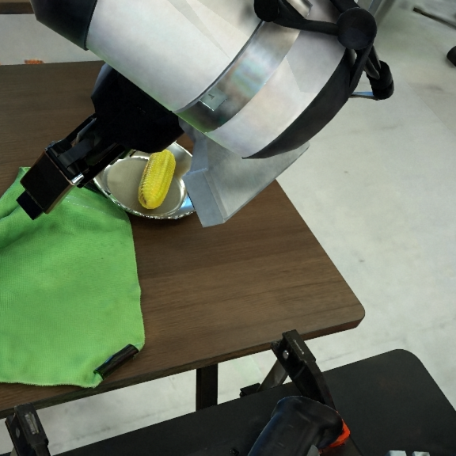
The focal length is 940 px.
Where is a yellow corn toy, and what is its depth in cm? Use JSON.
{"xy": [157, 172], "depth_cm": 102.8}
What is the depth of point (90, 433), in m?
1.635
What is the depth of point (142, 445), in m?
0.776
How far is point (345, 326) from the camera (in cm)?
101.9
